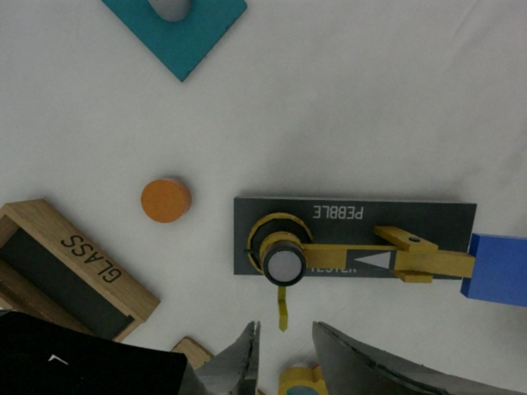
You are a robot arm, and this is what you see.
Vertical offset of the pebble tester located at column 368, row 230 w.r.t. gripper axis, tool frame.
1.7 cm up

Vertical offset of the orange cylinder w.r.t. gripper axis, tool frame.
4.1 cm up

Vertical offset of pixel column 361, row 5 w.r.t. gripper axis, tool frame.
18.7 cm up

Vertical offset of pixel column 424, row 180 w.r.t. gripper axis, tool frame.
5.5 cm up

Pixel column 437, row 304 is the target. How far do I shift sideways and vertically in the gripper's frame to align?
15.7 cm to the right, then 6.5 cm down

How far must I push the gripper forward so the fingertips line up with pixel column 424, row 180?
8.5 cm

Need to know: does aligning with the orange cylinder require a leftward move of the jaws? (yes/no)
Yes

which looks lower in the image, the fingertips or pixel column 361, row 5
The fingertips

